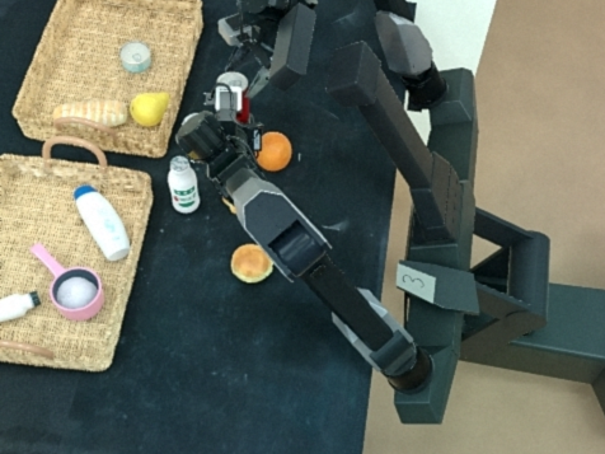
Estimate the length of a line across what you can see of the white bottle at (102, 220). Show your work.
True span: about 5.6 cm
Opposite edges: (89, 229), (116, 212)
Apparent span = sqrt((116 - 89)^2 + (229 - 212)^2) = 32 px
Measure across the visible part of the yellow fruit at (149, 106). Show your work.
True span: about 6.4 cm
Opposite edges: (149, 93), (149, 125)
Apparent span = 125 - 93 = 32 px
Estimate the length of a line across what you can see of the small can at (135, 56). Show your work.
True span: about 6.9 cm
Opposite edges: (133, 40), (137, 72)
Apparent span = sqrt((137 - 133)^2 + (72 - 40)^2) = 32 px
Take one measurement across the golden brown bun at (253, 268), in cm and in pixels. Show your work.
True span: about 7.2 cm
Opposite edges: (237, 249), (263, 279)
Apparent span = sqrt((263 - 237)^2 + (279 - 249)^2) = 40 px
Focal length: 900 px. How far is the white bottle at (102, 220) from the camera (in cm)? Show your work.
Distance from the camera = focal length * true span / apparent span = 900 * 5.6 / 32 = 157.5 cm
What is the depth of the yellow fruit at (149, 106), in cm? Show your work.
Distance from the camera = focal length * true span / apparent span = 900 * 6.4 / 32 = 180.0 cm
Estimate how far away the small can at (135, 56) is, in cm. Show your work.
Distance from the camera = focal length * true span / apparent span = 900 * 6.9 / 32 = 194.1 cm
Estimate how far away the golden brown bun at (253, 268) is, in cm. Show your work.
Distance from the camera = focal length * true span / apparent span = 900 * 7.2 / 40 = 162.0 cm
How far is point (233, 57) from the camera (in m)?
1.599
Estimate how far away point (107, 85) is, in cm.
184.2
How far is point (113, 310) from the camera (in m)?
1.528
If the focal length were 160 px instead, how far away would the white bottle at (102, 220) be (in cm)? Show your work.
Distance from the camera = focal length * true span / apparent span = 160 * 5.6 / 32 = 28.0 cm
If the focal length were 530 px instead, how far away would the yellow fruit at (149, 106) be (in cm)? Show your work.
Distance from the camera = focal length * true span / apparent span = 530 * 6.4 / 32 = 106.0 cm
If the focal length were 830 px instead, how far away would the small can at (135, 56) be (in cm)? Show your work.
Distance from the camera = focal length * true span / apparent span = 830 * 6.9 / 32 = 179.0 cm
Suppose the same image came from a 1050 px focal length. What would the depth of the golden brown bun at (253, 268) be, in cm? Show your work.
Distance from the camera = focal length * true span / apparent span = 1050 * 7.2 / 40 = 189.0 cm
